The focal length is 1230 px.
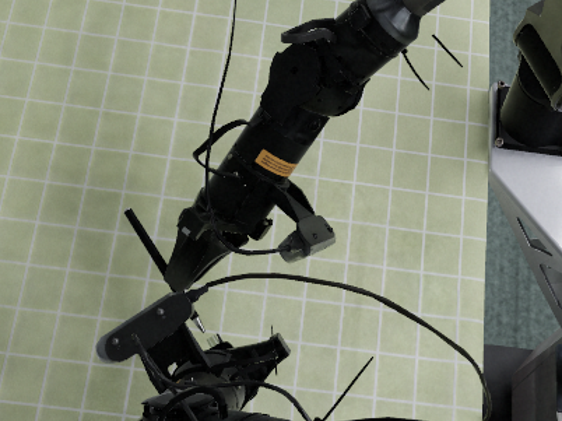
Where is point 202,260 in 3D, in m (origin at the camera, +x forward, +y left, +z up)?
(1.098, 0.070, -0.045)

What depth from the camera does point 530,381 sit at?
167.4 centimetres

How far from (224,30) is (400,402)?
467 mm

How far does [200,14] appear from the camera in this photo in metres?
1.383

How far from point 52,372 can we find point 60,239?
14.1 cm

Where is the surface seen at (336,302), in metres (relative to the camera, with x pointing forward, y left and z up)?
(1.229, -0.055, -0.093)

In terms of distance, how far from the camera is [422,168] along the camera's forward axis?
4.302 ft

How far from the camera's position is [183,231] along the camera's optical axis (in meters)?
1.044

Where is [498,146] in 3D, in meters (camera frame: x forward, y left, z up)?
(1.309, -0.234, 0.069)

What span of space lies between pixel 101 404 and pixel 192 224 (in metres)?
0.229

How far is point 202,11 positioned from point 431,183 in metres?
0.325

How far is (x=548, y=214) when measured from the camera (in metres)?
1.317

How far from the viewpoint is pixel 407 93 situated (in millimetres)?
1356

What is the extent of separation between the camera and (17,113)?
1.304 meters

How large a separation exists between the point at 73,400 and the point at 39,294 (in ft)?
0.378

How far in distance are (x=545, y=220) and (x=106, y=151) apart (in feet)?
1.554

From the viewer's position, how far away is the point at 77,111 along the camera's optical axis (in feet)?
4.303

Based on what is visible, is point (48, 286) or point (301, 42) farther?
point (48, 286)

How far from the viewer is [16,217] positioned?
49.11 inches
